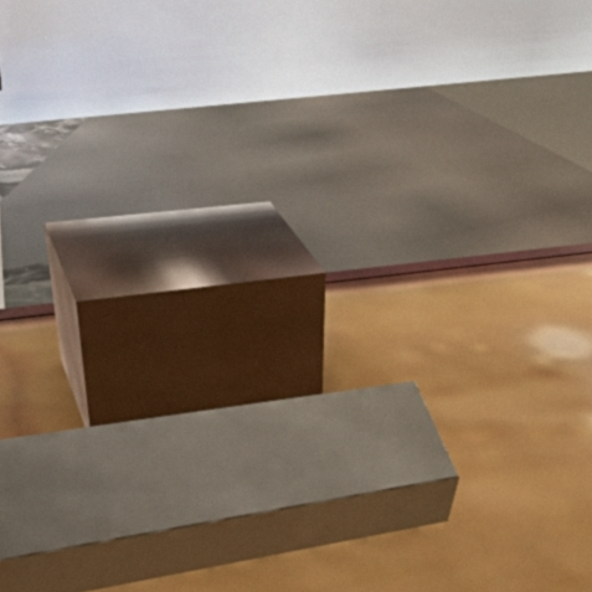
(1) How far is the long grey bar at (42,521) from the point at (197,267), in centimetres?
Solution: 12
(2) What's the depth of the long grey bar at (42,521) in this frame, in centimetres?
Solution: 13
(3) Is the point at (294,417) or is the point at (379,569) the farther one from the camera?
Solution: point at (379,569)
